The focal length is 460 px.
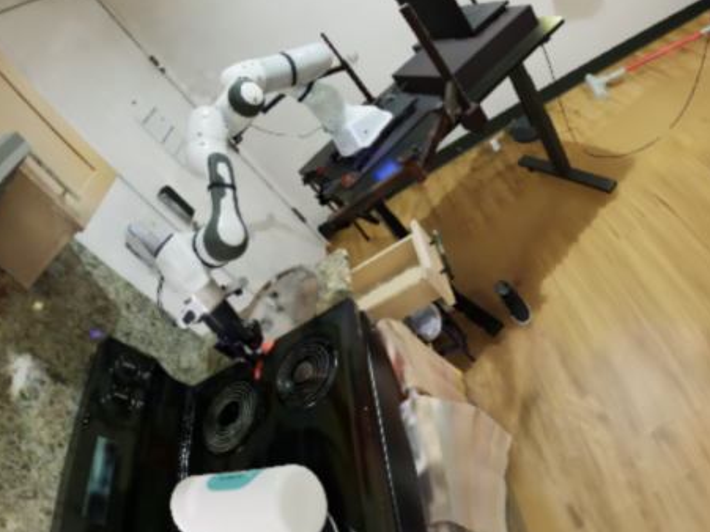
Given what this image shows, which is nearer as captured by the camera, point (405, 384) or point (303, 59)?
point (405, 384)

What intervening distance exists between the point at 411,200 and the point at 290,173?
0.768 meters

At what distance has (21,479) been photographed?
0.701 meters

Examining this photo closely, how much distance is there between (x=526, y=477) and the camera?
1.381 m

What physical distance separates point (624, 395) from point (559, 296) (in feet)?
1.736

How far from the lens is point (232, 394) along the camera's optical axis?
1.076m

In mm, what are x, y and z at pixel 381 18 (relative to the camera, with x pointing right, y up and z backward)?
(125, 1319, -2177)

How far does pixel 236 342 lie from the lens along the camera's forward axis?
101.4 cm

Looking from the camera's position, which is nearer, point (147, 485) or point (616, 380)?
point (147, 485)

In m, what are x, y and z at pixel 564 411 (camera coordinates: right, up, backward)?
(0.733, -0.528, -1.443)

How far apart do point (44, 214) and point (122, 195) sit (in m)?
0.688

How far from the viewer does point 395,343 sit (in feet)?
3.081

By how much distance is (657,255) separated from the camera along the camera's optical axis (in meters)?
1.540

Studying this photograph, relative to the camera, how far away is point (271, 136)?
8.451 feet

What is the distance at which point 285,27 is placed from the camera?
7.108ft

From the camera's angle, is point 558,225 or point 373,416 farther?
point 558,225

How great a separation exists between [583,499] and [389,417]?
0.876 m
